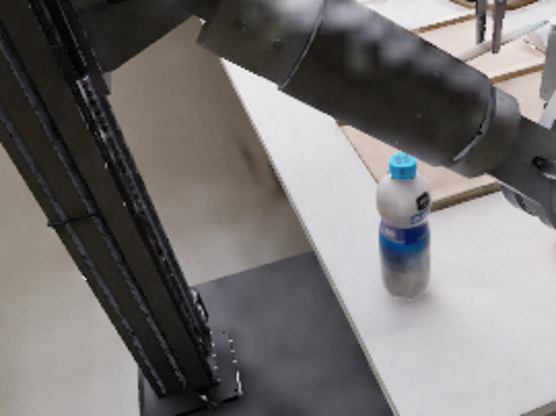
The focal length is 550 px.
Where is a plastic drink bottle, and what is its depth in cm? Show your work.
Location: (406, 266)
Opposite edges: (378, 234), (430, 234)
Size in the image = 430 − 378 = 52 px
Physical size ≈ 5.9 cm
Distance = focal length × physical size ÷ size in the image = 550 × 5.9 ÷ 52 = 62.4 cm
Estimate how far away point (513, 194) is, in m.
0.415
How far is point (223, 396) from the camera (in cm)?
108.3
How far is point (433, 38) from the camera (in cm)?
122.6
